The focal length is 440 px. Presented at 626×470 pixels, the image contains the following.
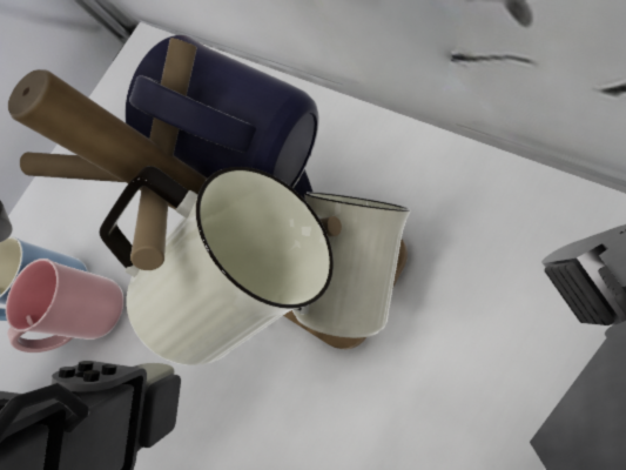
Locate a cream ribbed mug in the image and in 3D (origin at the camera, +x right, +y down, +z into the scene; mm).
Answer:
(224,254), at (-58, 13, 294)

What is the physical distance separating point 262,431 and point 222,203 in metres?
0.269

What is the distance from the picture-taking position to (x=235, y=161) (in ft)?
0.817

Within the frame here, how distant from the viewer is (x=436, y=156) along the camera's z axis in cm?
43.9

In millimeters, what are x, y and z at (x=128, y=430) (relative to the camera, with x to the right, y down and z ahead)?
(-55, 59, 135)

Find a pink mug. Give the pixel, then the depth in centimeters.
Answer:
[49,297], 54.9 centimeters

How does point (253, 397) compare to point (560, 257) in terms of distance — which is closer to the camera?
point (560, 257)

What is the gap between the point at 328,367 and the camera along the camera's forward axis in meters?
0.417

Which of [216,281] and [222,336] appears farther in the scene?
[222,336]

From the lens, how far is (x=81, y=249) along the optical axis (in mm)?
634

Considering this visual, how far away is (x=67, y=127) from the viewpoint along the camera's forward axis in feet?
0.622

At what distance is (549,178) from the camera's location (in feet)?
1.257

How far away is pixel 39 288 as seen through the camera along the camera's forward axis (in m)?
0.537

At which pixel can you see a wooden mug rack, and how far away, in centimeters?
(64, 107), 18.5 centimeters

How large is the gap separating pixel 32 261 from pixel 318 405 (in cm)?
38.3

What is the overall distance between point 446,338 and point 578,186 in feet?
0.575

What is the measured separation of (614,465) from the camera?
0.042 meters

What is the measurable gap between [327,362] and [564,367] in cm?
20.2

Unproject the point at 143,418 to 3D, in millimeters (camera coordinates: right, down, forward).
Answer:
(-52, 56, 137)

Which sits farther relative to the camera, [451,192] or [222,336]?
[451,192]
